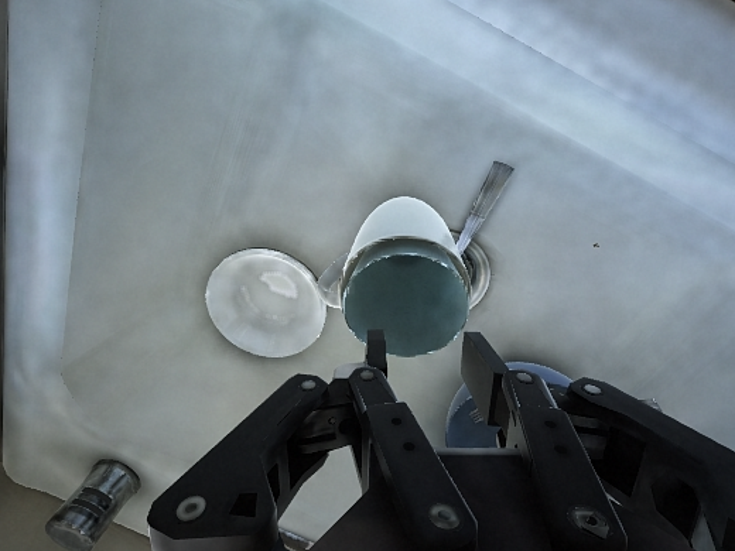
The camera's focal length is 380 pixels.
Let me know the depth of the chrome air gap cap at (77, 513).
~29 cm

Who's farther from the camera here, the white dish at (265, 283) or the spot at (341, 499)?
the white dish at (265, 283)

Assess if the spot at (27, 509) is at a larger distance from the camera than the spot at (156, 517). Yes or no?
yes

Tell me the distance from the viewpoint to the spot at (132, 40).
~20 cm

The chrome air gap cap at (77, 513) to the white dish at (265, 283), how far?
~26 cm

Need depth of the spot at (330, 76) from the camera.
~35 cm

How far apart are the spot at (156, 517) and the spot at (132, 40) in real space, point to point?
~24 cm

